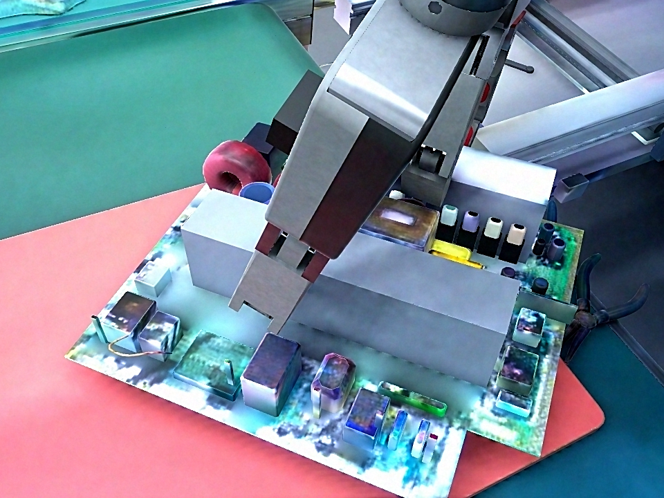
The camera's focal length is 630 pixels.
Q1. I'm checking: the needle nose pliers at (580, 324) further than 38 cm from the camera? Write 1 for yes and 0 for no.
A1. 1

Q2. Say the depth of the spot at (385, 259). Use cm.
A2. 45.5

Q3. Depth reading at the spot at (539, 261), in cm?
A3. 54.8

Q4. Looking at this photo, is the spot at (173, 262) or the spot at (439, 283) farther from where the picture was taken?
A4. spot at (173, 262)

